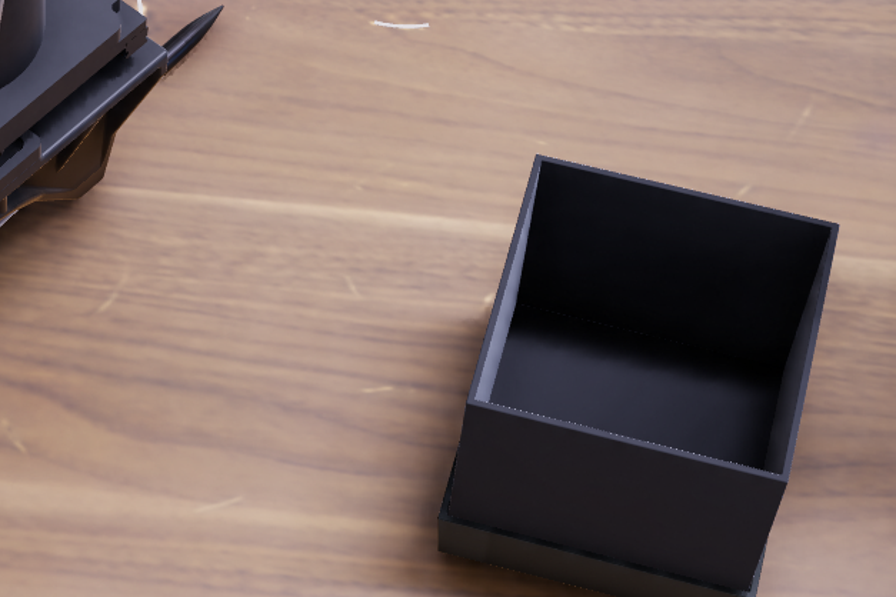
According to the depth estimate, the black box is thirty-one inches from the camera.
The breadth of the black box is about three inches.
